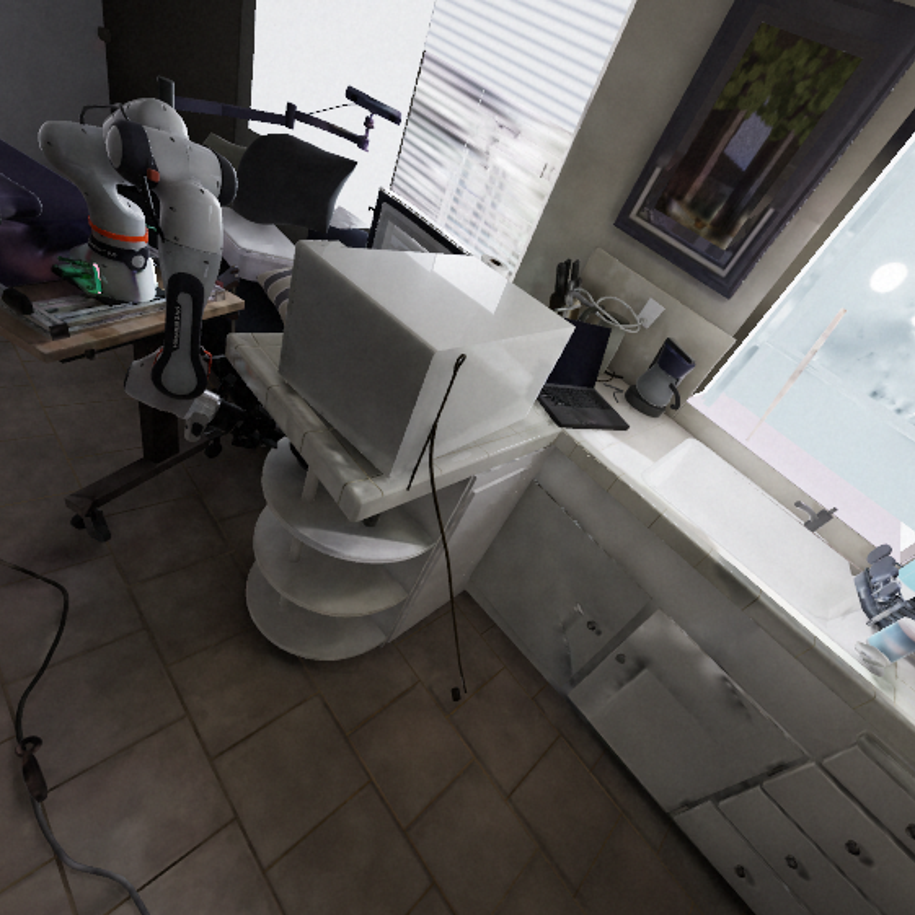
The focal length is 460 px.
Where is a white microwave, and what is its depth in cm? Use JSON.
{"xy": [380, 310], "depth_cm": 76.9}
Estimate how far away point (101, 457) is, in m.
1.732
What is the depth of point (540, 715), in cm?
171.3
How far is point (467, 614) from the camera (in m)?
1.900
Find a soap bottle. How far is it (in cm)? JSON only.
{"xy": [889, 641], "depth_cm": 115.2}
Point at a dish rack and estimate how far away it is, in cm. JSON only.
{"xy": [881, 573], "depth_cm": 132.3}
